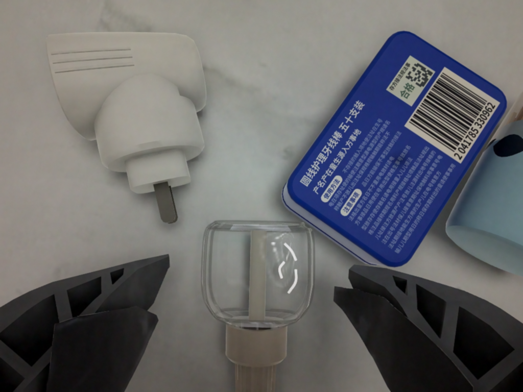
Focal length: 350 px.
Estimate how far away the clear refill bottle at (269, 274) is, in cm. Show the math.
True size ≈ 4.5 cm
Endpoints: (200, 274), (315, 274)
Size in pixels = 315 − 200 = 115 px
Depth = focal length × true size ÷ size in pixels = 350 × 4.5 ÷ 115 = 13.7 cm
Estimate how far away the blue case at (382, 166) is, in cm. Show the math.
True size ≈ 8.8 cm
Endpoints: (334, 242), (452, 58)
Size in pixels = √((452 − 334)² + (242 − 58)²) = 219 px
Depth = focal length × true size ÷ size in pixels = 350 × 8.8 ÷ 219 = 14.1 cm
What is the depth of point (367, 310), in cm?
9.6
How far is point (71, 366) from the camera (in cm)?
6.4
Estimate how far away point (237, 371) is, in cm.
14.0
